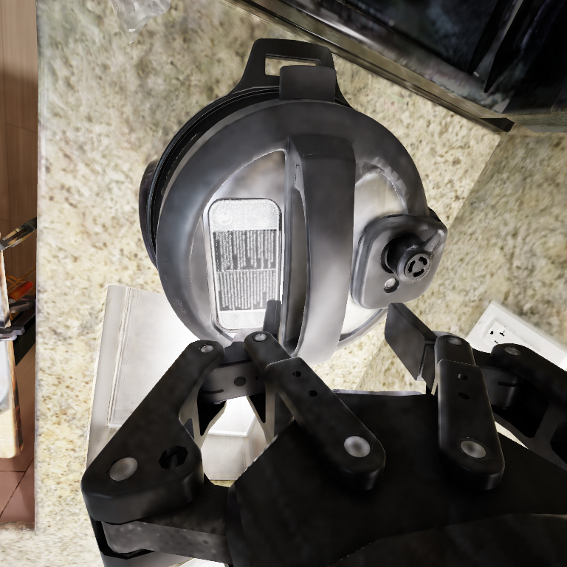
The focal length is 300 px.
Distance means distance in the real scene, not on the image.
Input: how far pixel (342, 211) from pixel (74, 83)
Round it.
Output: 38 cm.
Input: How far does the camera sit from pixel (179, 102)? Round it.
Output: 38 cm.
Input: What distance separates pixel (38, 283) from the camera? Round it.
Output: 45 cm.
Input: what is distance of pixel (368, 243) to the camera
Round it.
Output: 22 cm.
